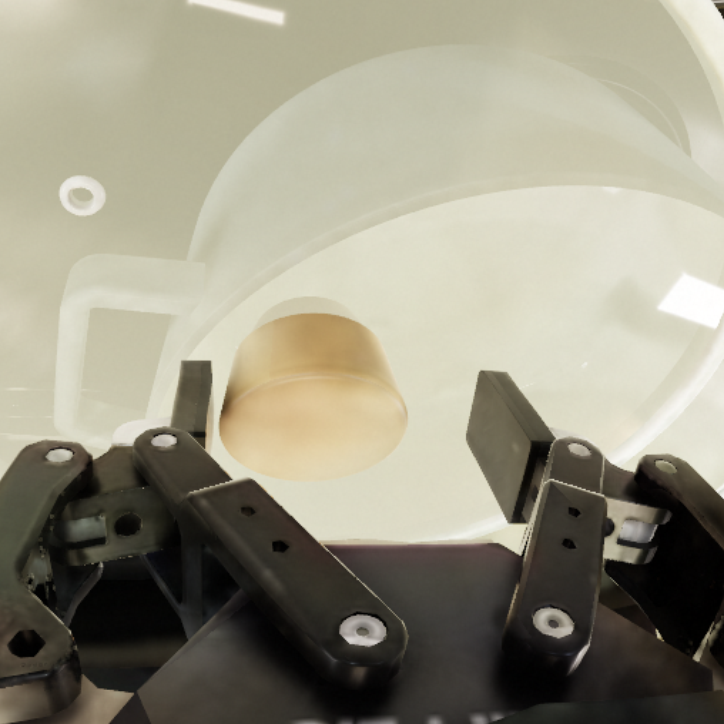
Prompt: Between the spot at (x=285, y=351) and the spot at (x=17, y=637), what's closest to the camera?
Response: The spot at (x=17, y=637) sits closer.

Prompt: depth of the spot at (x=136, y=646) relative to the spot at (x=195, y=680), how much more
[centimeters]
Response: The spot at (x=136, y=646) sits 20.1 centimetres further back.

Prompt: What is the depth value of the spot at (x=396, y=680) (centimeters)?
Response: The camera is 7.5 centimetres from the spot at (x=396, y=680).

